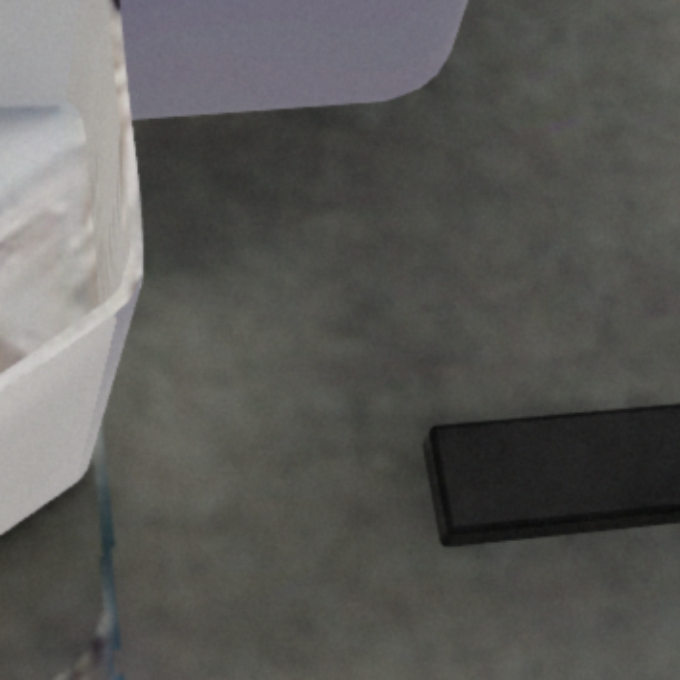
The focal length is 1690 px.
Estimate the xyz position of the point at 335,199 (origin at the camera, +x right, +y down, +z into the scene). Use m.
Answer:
(-0.003, -0.091, 1.101)

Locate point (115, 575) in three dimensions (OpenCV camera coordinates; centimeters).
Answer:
(-12.8, 13.5, 97.2)

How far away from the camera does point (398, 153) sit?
1123 millimetres

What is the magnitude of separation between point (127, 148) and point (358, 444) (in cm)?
29.2

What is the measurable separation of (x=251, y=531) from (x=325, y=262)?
0.617ft

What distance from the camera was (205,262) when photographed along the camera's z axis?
1069mm

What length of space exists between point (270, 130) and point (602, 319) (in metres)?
0.250

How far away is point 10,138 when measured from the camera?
912 millimetres

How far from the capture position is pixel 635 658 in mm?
992

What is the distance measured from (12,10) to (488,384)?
14.80 inches

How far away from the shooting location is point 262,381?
3.406 feet

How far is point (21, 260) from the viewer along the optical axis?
89.5 cm

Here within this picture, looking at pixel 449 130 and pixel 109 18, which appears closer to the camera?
pixel 109 18

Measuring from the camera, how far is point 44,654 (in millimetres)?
948

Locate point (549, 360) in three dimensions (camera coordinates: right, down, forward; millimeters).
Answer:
(133, 13, 1071)

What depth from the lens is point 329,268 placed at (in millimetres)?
1079

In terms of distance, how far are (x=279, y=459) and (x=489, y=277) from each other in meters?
0.189

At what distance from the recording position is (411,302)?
1.076m

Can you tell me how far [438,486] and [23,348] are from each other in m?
0.267
